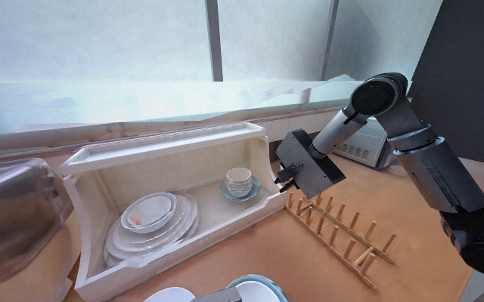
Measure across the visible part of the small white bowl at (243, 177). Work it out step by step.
Real size ≈ 9.7 cm
Edges: (226, 175), (250, 175)
Apparent size = 250 - 226 = 24 px
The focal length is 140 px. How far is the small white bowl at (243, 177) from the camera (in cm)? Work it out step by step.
Depth = focal length × real size / apparent size = 140 × 9.7 / 24 = 56.6 cm
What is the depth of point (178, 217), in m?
0.45
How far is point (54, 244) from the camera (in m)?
0.32
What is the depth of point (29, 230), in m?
0.28
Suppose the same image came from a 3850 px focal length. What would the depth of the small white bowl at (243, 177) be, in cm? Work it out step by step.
Depth = focal length × real size / apparent size = 3850 × 9.7 / 24 = 1556.0 cm
